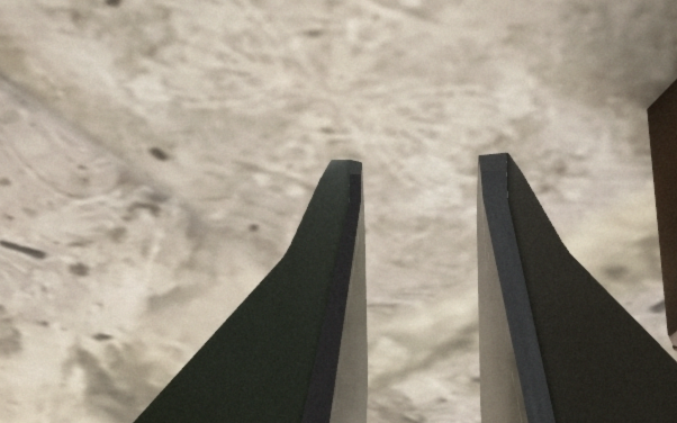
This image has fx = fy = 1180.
Identify the one closer to the camera: the spot at pixel (660, 136) or the spot at pixel (524, 204). Answer in a sentence. Comparing the spot at pixel (660, 136) and the spot at pixel (524, 204), the smaller distance from the camera belongs to the spot at pixel (524, 204).
How far away from the viewer does the spot at pixel (206, 372) sit? Answer in a sentence. In camera coordinates, the spot at pixel (206, 372) has a depth of 0.129m.
Range to the spot at pixel (342, 253)? Answer in a sentence. The depth of the spot at pixel (342, 253) is 0.148m.
Give me the depth of the spot at pixel (595, 338). Answer in a sentence. The camera is separated from the spot at pixel (595, 338) by 0.131m.
How far does the camera sit from the spot at pixel (285, 296)? Answer in a sentence. The spot at pixel (285, 296) sits 0.141m from the camera.
Compute the depth of the spot at pixel (551, 308) in camera coordinates. Answer in a sentence. The distance between the lens and the spot at pixel (551, 308) is 0.136m.
